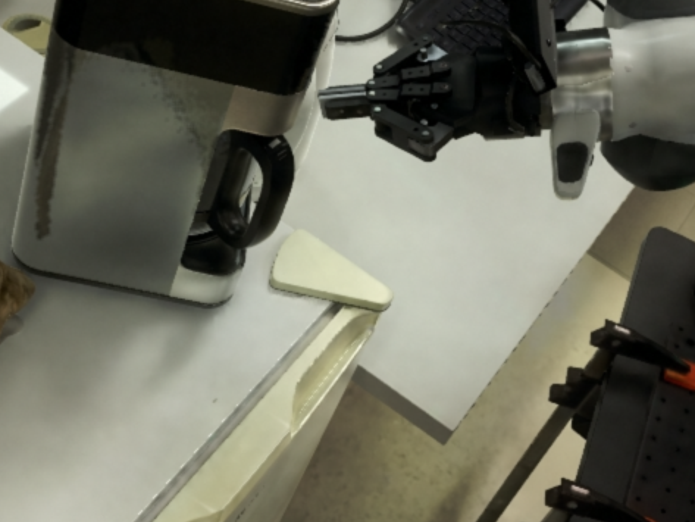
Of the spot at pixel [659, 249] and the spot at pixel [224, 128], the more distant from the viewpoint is the spot at pixel [659, 249].
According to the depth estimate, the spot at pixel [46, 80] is 111.6 centimetres from the camera.
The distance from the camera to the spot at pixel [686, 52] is 108.3 centimetres.
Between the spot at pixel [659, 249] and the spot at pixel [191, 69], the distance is 67.7 centimetres.
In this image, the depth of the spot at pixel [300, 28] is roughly 105.5 centimetres.
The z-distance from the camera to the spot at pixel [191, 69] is 108.7 centimetres.
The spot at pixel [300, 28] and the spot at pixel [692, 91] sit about 29.7 centimetres from each other.
